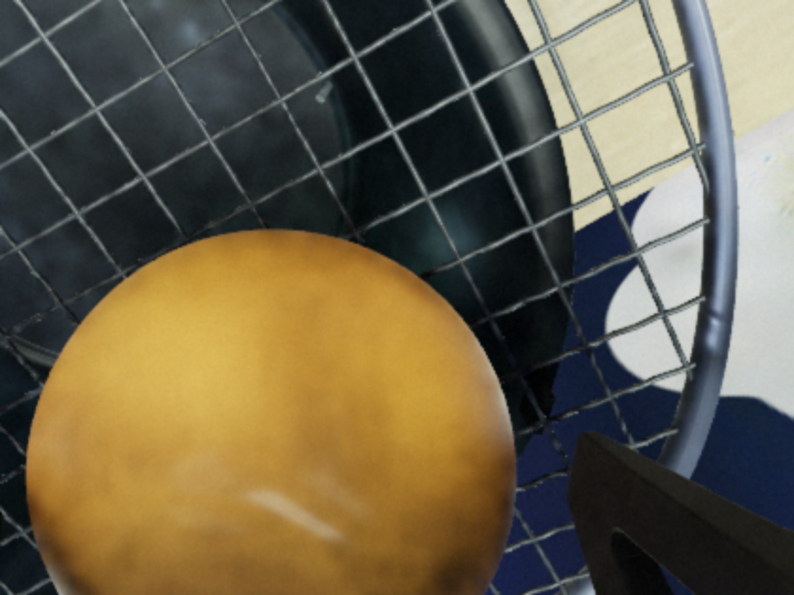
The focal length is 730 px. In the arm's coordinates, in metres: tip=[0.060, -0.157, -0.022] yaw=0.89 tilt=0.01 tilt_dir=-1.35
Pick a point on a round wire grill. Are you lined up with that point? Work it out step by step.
Round wire grill: at (709, 110)
Going straight down, the gripper lands at: (285, 349)
Offset right in the image: about 0.069 m
Offset up in the image: about 0.050 m
Image right, in the arm's axes = (cos(yaw), sin(yaw)) = (cos(0.89), sin(0.89)) = (0.629, 0.777)
Image up, in the arm's axes = (-sin(yaw), cos(yaw)) = (-0.777, 0.629)
Move = offset right * image right + offset up * image up = 0.069 * (0.629, 0.777) + 0.050 * (-0.777, 0.629) = (0.005, 0.085) m
Goal = tip + move = (0.060, -0.157) + (0.005, 0.085) = (0.065, -0.072) m
Distance to move = sqrt(0.005^2 + 0.085^2) = 0.085 m
Lined up (within 0.02 m)? 0.085 >= 0.02, so no
